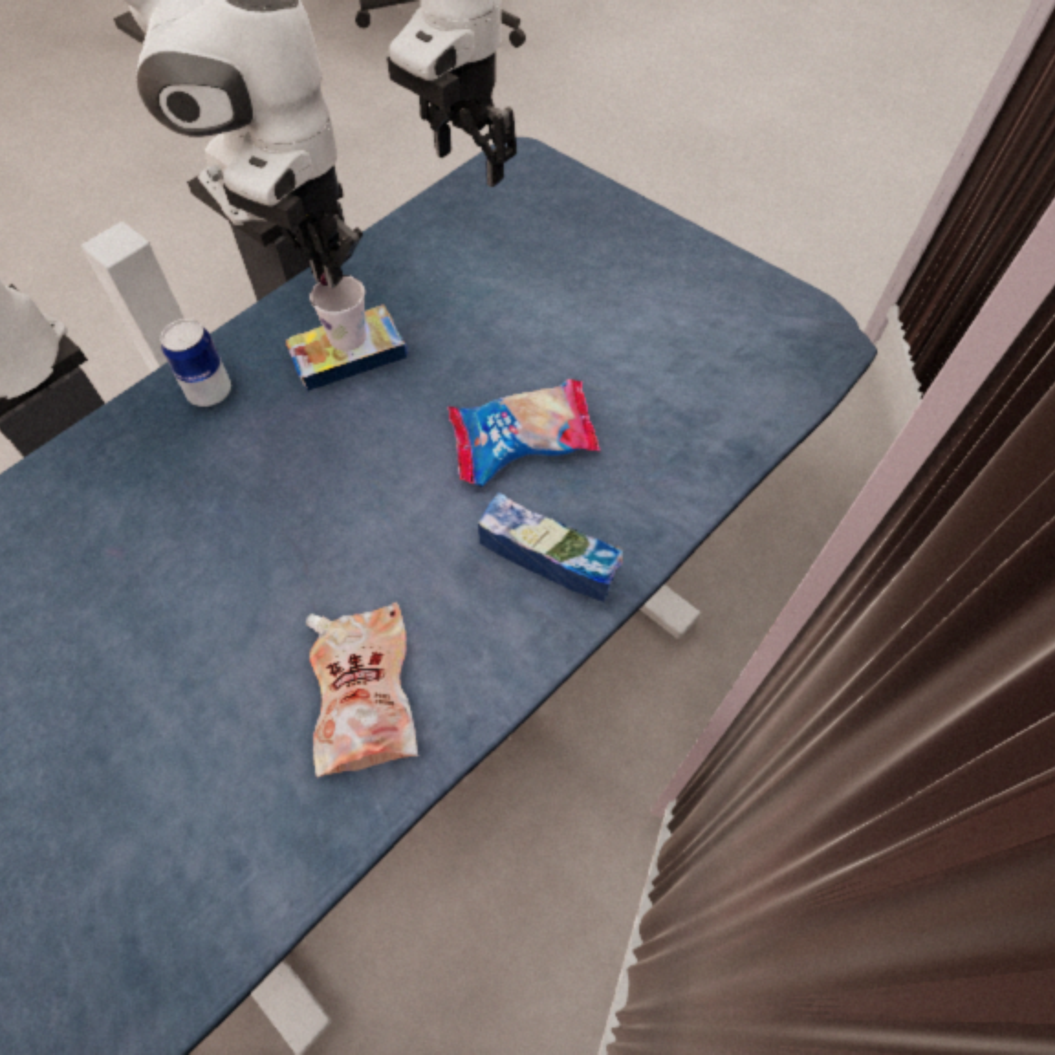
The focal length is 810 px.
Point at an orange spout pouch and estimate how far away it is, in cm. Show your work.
Position in the image: (358, 674)
Endpoints: (351, 615), (367, 767)
Span in pixels = √((367 - 351)² + (767 - 615)²) = 153 px
Real span ≈ 17.7 cm
Distance = focal length × real span / span in pixels = 810 × 17.7 / 153 = 93.7 cm
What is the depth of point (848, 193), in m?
2.403
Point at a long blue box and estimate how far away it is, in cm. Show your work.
Position in the image: (565, 565)
Endpoints: (482, 517), (613, 576)
Span in pixels = √((613 - 482)² + (576 - 517)²) = 144 px
Real span ≈ 17.2 cm
Distance = focal length × real span / span in pixels = 810 × 17.2 / 144 = 96.8 cm
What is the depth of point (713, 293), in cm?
120.6
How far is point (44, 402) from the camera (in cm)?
117.0
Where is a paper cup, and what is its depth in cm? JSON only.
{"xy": [328, 303], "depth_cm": 112.4}
